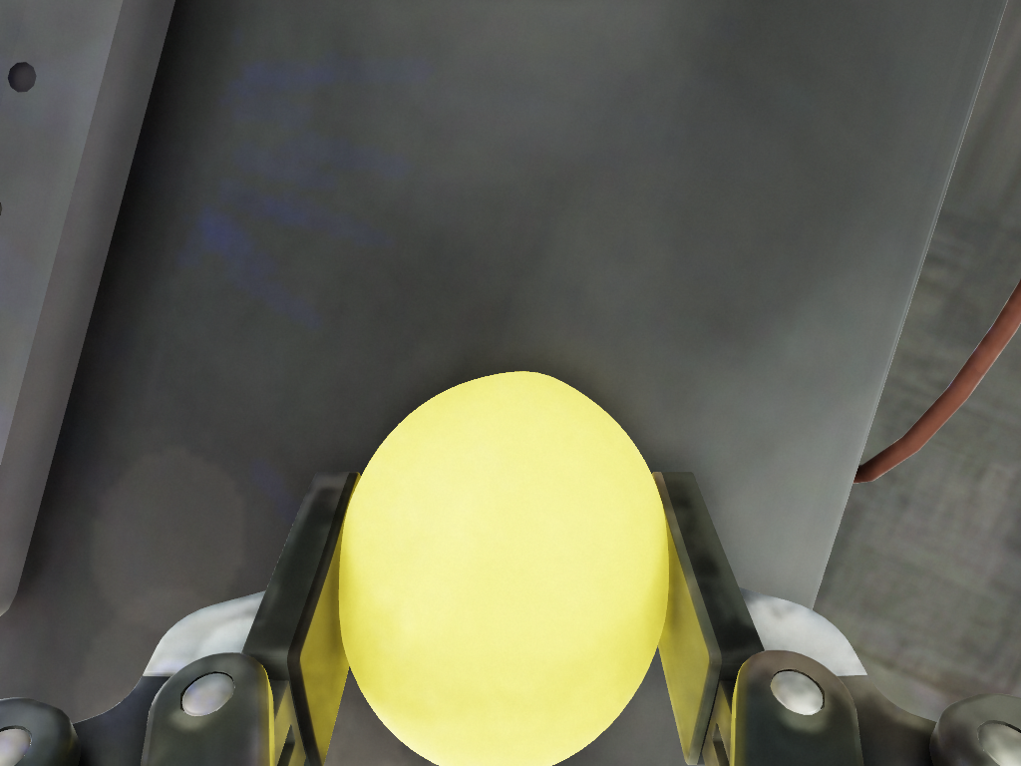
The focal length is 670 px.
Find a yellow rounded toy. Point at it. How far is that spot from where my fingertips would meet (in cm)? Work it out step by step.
Where the fingertips would meet: at (504, 509), depth ≈ 11.8 cm
Yellow rounded toy: at (495, 607), depth ≈ 8.2 cm
Ahead = object depth − fingertip depth = 8.2 − 11.8 = -3.6 cm
Right of the fingertips ≈ -0.1 cm
Down from the fingertips ≈ 0.5 cm
Total distance = √(ahead² + right² + down²) = √((-3.6)² + (-0.1)² + 0.5²) = 3.6 cm
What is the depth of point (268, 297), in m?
0.139
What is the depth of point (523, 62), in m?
0.132
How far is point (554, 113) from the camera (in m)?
0.132
